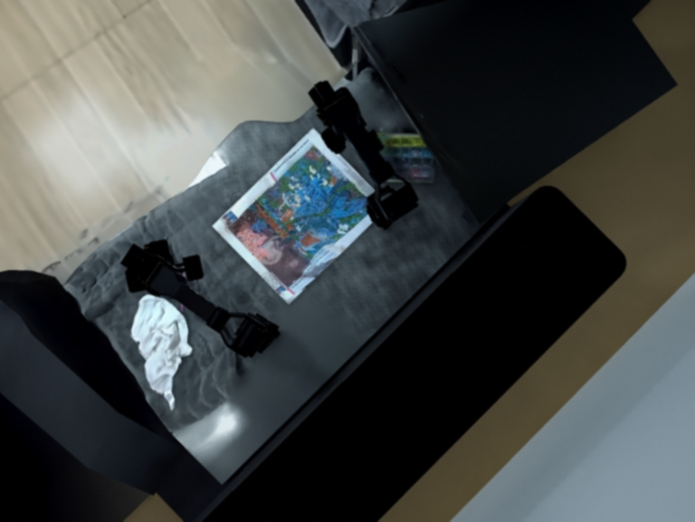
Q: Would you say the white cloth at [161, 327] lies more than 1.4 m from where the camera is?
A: Yes.
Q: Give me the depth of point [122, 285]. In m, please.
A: Approximately 2.23 m.
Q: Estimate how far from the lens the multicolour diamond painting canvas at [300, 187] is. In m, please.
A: Approximately 2.25 m.
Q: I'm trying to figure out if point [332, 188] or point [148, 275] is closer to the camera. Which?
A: Point [148, 275].
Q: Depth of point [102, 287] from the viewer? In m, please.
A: Approximately 2.22 m.
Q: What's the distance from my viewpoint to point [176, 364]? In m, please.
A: Approximately 2.20 m.
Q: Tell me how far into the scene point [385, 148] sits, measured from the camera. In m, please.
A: Approximately 2.22 m.
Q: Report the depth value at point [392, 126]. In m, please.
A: Approximately 2.27 m.
